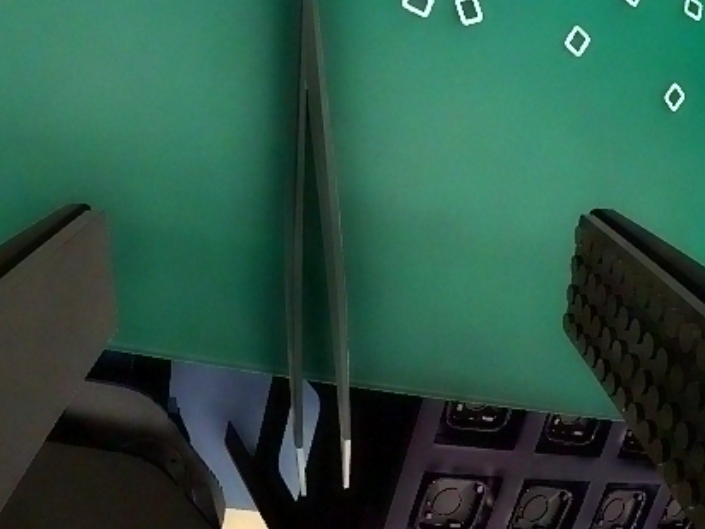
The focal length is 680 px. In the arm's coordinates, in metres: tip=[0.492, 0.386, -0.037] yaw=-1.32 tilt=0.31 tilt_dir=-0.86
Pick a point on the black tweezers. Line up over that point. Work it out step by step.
Black tweezers: at (312, 69)
Where the gripper would land: (302, 224)
Error right in the image ≈ 0.001 m
Error up in the image ≈ 0.032 m
Image right, in the arm's axes = (cos(yaw), sin(yaw)) = (cos(-1.32), sin(-1.32)) = (0.248, -0.969)
Image up, in the arm's axes = (-sin(yaw), cos(yaw)) = (0.969, 0.248)
Move = error right * image right + error up * image up = 0.001 * (0.248, -0.969) + 0.032 * (0.969, 0.248) = (0.031, 0.007) m
Goal = tip + move = (0.492, 0.386) + (0.031, 0.007) = (0.523, 0.393) m
Distance to move = sqrt(0.031^2 + 0.007^2) = 0.032 m
Lined up to begin with (within 0.02 m)? 0.032 >= 0.02, so no
